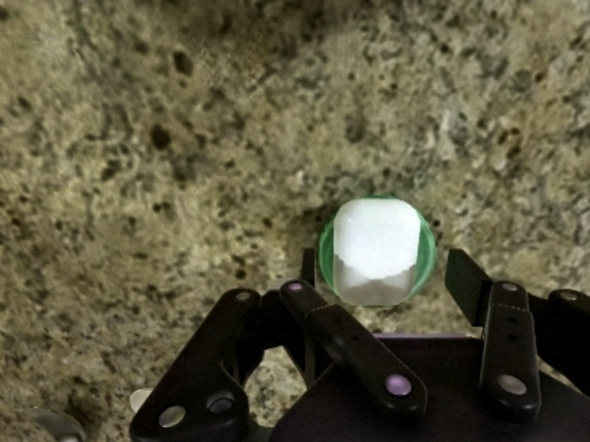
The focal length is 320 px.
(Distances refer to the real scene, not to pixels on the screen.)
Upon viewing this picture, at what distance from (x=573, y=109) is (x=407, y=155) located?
0.301 feet

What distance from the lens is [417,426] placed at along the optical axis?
66 millimetres

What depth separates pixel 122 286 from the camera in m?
0.22

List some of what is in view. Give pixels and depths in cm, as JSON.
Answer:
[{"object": "silver spoon", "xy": [56, 429], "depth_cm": 26.6}, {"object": "white rounded block", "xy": [383, 259], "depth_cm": 15.7}]

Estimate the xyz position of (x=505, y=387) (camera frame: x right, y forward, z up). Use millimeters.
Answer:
(47, 65, -37)

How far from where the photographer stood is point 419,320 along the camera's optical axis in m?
0.21

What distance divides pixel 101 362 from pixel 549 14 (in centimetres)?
34.8

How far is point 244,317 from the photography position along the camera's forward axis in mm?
106

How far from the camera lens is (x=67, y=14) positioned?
0.573 ft

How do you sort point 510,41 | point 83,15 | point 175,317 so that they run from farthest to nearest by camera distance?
point 175,317, point 83,15, point 510,41

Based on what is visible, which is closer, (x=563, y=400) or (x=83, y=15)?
(x=563, y=400)

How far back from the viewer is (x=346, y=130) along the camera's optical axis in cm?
17.7

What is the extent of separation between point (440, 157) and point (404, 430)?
0.15m

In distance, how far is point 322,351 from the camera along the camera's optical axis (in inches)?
3.81

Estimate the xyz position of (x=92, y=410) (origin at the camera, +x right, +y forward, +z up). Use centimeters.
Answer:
(-15.2, 26.2, -14.5)

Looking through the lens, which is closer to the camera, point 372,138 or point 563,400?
point 563,400

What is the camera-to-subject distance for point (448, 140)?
0.564 ft

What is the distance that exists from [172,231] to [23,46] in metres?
0.12
